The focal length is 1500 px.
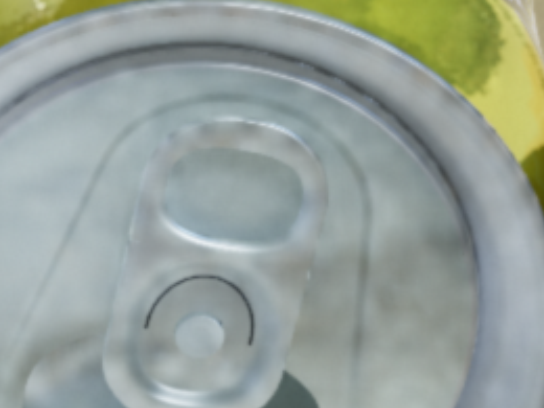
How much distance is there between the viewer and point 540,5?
310mm

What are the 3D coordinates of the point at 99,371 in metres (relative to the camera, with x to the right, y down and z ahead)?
(-0.013, 0.013, 0.116)

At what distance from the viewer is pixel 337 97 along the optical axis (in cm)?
10.6

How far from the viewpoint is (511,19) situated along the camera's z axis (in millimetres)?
118

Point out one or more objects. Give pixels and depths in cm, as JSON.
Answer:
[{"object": "yellow soda can", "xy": [178, 59], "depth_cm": 10.4}]

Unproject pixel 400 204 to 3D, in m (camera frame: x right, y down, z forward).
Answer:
(0.009, 0.000, 0.110)

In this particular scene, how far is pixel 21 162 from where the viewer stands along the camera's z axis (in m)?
0.106

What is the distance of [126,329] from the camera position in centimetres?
11.0

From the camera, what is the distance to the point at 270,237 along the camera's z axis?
0.361 ft

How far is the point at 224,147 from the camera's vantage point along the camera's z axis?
0.105 m

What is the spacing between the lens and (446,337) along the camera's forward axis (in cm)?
11.5

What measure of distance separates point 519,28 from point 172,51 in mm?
30
